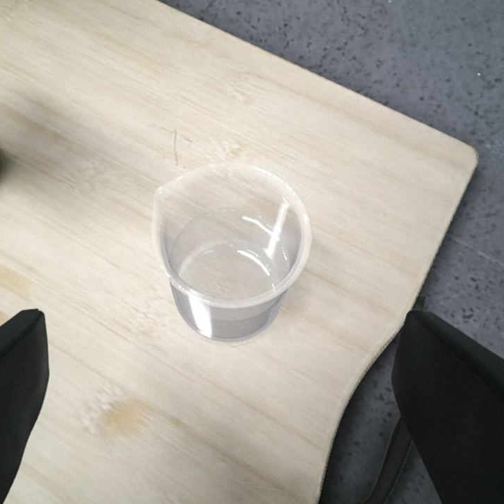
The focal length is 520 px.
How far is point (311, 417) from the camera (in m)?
0.192
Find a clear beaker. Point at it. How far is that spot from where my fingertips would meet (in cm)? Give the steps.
Where the fingertips would meet: pixel (227, 338), depth ≈ 12.5 cm
Clear beaker: pixel (226, 238), depth ≈ 18.6 cm
Ahead = object depth − fingertip depth = 18.6 − 12.5 = 6.1 cm
Right of the fingertips ≈ 0.0 cm
Down from the fingertips ≈ -2.4 cm
Straight-line distance = √(ahead² + right² + down²) = √(6.1² + 0.0² + (-2.4)²) = 6.6 cm
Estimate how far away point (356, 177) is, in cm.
23.5
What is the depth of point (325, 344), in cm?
20.4
